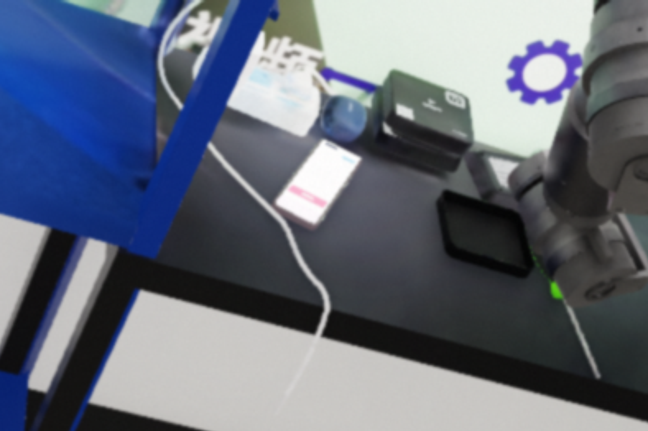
Q: What's the grasp width for the blue computer mouse at pixel [344, 125]? Answer in feet.
A: Roughly 0.2 feet.
